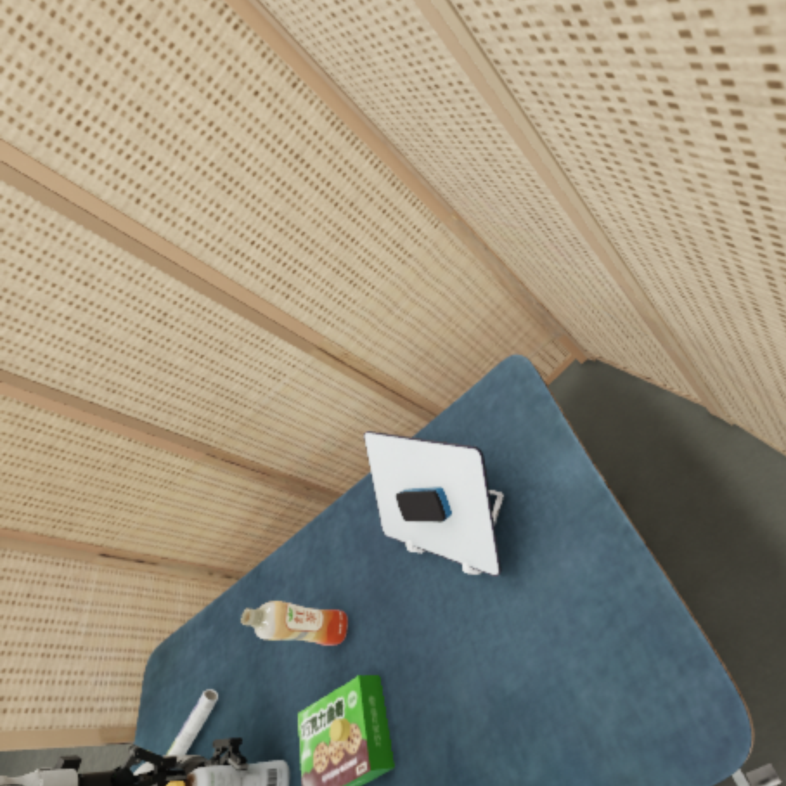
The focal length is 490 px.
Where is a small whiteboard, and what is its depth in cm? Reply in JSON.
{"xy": [452, 468], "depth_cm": 80.8}
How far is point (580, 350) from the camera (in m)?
1.748
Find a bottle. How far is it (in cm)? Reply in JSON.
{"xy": [326, 632], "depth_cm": 95.1}
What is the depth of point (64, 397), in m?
1.203
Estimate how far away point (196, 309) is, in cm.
116.1
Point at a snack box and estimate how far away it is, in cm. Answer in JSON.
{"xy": [364, 698], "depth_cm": 83.9}
